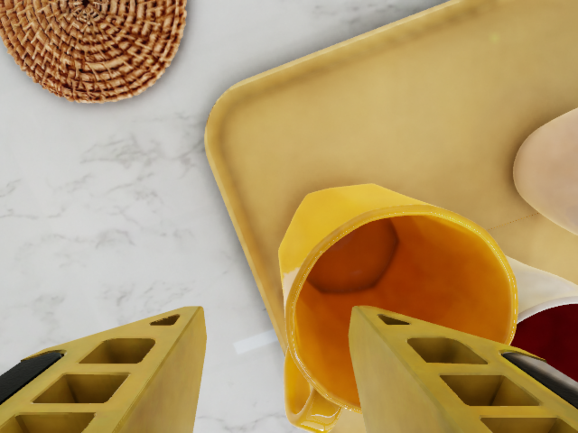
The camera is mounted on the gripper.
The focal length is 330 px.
- Estimate how much forward motion is left before the fingertips draw level with the point at (320, 47). A rough figure will do. Spell it out.
- fourteen centimetres
- Give me the range from the camera to the point at (84, 102). A rough figure will do. Spell it out.
- nineteen centimetres
- Left of the end effector or right of it, where's the point at (515, 69)?
- right
- vertical offset of the point at (320, 47) from the tool axis in the gripper's frame? A rough figure will do. Spell it out.
- seven centimetres up
- Does the point at (320, 47) appear on the left or right relative to the tool tip?
- right
